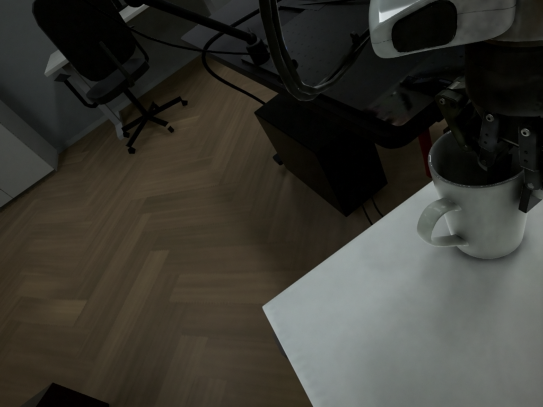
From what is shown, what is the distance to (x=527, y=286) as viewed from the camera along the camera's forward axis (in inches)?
13.81

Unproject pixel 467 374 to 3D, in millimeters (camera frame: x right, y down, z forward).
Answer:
(178, 156, 327)

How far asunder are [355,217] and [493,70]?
1.272 m

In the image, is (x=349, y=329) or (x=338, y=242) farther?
(x=338, y=242)

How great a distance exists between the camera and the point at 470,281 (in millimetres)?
378

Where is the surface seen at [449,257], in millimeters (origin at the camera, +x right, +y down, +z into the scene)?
(200, 61, 404)

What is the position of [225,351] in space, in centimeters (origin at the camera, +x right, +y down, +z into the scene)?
(-16.9, 53.8, 131.1)

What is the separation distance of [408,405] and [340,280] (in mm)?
152

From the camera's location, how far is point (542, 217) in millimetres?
387

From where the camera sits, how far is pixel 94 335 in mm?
1671

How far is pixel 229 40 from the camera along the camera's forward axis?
1144 mm

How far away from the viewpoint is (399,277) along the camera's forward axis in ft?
1.360

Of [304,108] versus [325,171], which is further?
[304,108]

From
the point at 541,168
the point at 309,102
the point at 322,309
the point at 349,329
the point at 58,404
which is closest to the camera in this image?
the point at 541,168

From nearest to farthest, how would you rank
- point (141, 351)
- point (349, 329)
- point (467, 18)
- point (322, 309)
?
point (467, 18) → point (349, 329) → point (322, 309) → point (141, 351)

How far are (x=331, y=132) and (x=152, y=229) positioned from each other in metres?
1.246

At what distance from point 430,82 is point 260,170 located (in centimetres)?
145.1

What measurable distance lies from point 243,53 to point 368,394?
2.383 feet

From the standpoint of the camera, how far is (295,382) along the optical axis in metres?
1.127

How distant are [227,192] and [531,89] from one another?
178.9 centimetres

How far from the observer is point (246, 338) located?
1.307 metres

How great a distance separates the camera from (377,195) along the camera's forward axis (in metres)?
1.470
